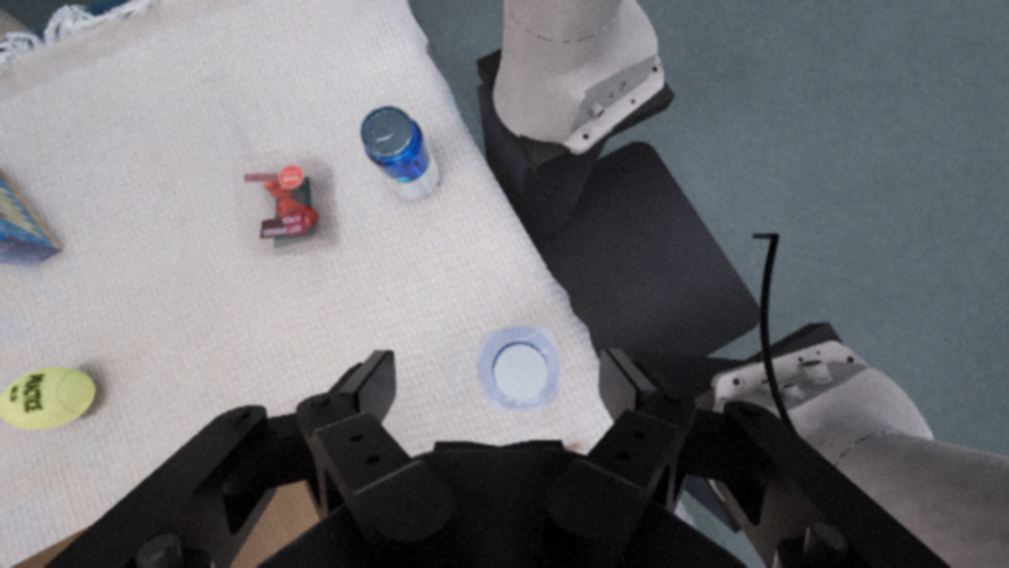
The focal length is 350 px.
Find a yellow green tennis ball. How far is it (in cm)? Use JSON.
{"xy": [46, 407], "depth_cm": 37.2}
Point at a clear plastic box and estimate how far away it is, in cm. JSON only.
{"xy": [294, 177], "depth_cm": 41.2}
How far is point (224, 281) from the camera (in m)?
0.45
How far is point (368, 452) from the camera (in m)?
0.07
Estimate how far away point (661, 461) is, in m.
0.07
